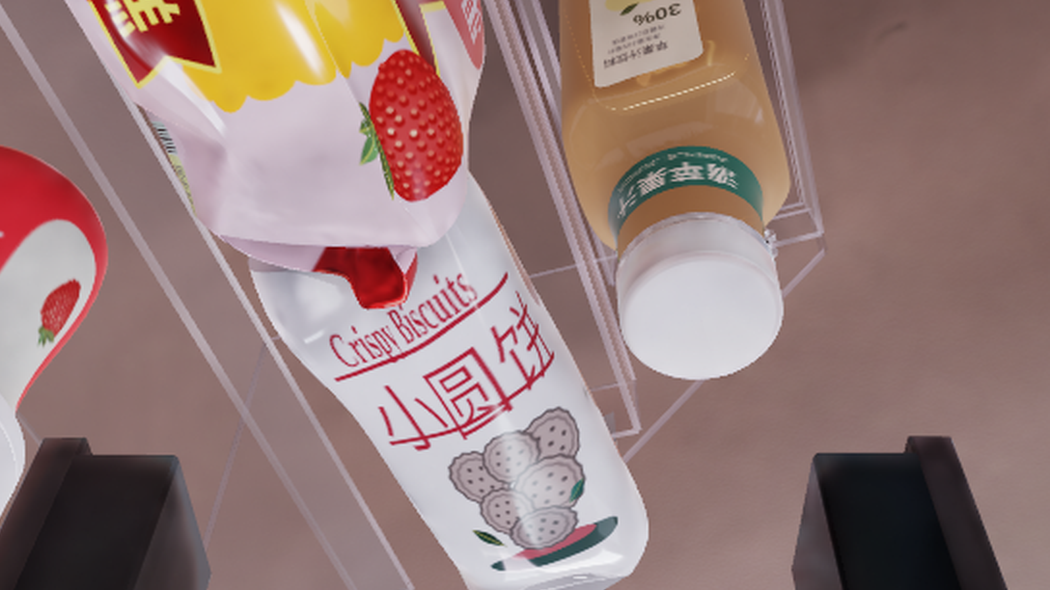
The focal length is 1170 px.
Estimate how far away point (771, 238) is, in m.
0.44
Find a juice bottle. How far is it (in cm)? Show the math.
Position in the image: (641, 108)
Opposite edges: (561, 130), (762, 73)
Apparent span = sqrt((762 - 561)^2 + (130 - 73)^2) = 209 px
Physical span ≈ 5.6 cm
Distance from the camera = focal length * physical span / apparent span = 1170 * 5.6 / 209 = 31.3 cm
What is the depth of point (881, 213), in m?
0.46
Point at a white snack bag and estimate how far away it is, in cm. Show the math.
Position in the image: (518, 405)
Opposite edges: (380, 453), (569, 352)
Apparent span = sqrt((569 - 380)^2 + (453 - 352)^2) = 214 px
Physical span ≈ 5.5 cm
Distance from the camera = focal length * physical span / apparent span = 1170 * 5.5 / 214 = 30.1 cm
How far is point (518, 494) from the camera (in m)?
0.30
